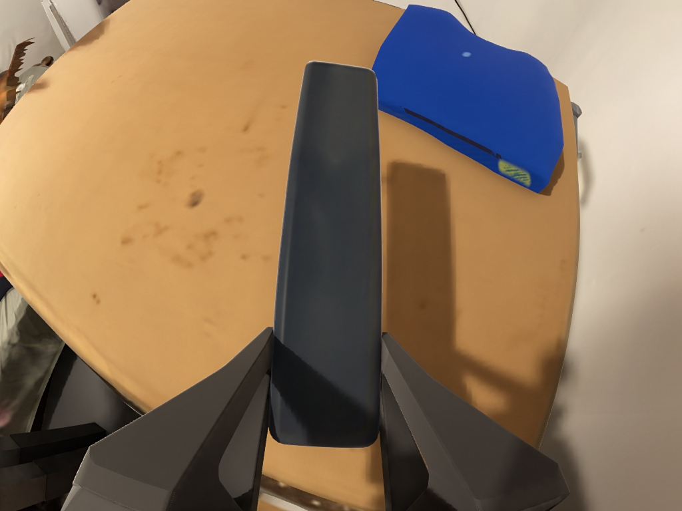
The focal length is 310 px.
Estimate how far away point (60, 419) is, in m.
0.60
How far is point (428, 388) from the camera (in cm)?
6.6
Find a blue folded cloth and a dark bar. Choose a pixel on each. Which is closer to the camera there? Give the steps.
Blue folded cloth: pixel (487, 96), depth ≈ 20.8 cm
Dark bar: pixel (336, 307), depth ≈ 9.9 cm
Depths: 9.9 < 20.8
Answer: dark bar
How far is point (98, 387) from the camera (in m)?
0.67
